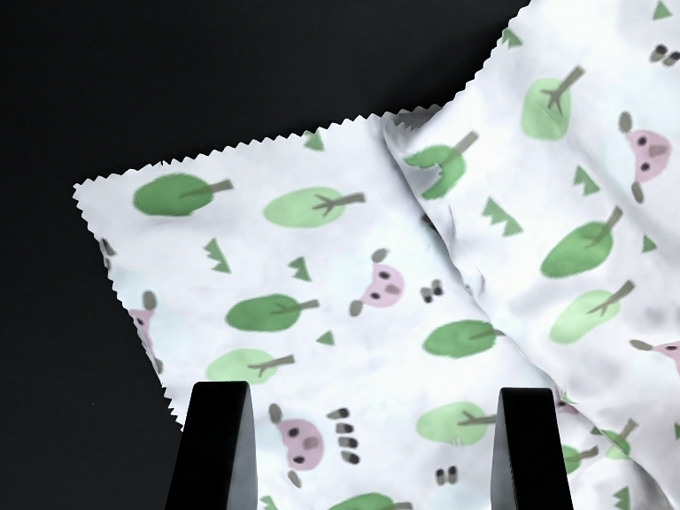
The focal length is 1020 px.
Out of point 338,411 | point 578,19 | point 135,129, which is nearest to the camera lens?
point 578,19

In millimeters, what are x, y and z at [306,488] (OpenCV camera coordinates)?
(-9, 66, 286)

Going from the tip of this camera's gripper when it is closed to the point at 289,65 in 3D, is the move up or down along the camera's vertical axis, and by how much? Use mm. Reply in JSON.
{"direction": "up", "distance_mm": 67}

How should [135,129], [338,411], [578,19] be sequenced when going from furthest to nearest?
1. [338,411]
2. [135,129]
3. [578,19]

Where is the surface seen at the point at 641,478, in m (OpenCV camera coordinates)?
(0.085, 0.063, 0.283)

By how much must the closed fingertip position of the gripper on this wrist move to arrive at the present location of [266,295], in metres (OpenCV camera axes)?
(-0.023, -0.014, 0.118)

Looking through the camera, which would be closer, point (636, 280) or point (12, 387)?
point (636, 280)

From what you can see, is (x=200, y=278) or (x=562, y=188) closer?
(x=562, y=188)

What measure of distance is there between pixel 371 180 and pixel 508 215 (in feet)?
0.114

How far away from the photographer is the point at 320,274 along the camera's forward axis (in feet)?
0.840

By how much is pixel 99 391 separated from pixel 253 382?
43 millimetres

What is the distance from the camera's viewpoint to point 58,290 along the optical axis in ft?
0.867

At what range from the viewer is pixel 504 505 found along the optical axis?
0.129 metres

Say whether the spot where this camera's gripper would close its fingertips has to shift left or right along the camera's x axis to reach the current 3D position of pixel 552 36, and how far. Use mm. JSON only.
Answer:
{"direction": "right", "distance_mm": 42}

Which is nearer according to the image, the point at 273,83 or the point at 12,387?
the point at 273,83

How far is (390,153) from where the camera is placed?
23.7 centimetres

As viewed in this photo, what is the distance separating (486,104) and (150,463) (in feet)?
0.486

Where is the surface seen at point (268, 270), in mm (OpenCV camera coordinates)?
(-18, 4, 256)

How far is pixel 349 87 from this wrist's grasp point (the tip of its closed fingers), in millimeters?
109

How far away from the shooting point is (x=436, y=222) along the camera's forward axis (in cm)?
23.5

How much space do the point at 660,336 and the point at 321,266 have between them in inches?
3.31

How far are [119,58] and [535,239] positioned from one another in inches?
4.01

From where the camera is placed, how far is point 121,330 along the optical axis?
0.886 feet

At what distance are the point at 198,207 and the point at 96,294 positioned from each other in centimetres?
3.9

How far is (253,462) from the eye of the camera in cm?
14.0

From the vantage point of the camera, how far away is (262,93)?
0.763 ft

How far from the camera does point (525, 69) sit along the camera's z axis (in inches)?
8.71
